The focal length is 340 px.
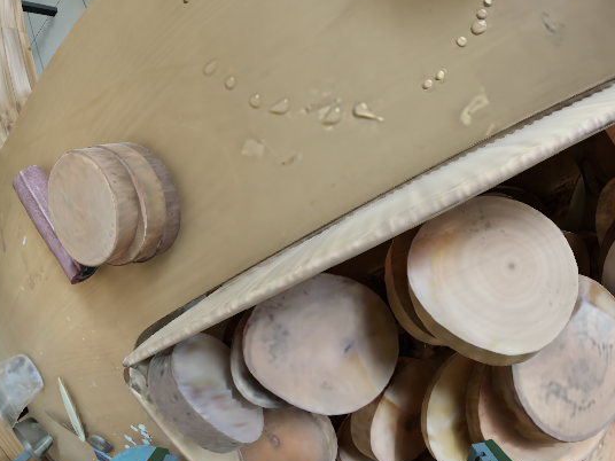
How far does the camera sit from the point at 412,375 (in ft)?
0.529

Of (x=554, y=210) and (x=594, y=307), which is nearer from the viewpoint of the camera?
(x=594, y=307)

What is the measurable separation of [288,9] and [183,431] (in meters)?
0.224

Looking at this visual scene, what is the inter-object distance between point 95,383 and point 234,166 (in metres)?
0.302

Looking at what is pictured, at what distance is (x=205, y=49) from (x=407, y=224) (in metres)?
0.160

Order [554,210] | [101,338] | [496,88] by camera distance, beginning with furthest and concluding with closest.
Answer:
1. [101,338]
2. [554,210]
3. [496,88]

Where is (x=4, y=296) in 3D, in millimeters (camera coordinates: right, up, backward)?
(-425, -82, -328)

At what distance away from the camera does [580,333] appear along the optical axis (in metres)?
0.103

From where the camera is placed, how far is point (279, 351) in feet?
0.464

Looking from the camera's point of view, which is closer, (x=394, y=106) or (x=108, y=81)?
(x=394, y=106)

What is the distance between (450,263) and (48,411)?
0.621 metres

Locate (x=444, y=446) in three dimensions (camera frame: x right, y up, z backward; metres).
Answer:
(0.063, -0.097, -0.121)

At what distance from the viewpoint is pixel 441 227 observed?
0.124m

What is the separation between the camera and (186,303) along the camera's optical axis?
0.221 m

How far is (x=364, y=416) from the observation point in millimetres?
148

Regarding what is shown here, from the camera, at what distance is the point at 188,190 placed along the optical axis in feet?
0.653

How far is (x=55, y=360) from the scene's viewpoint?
0.315 metres
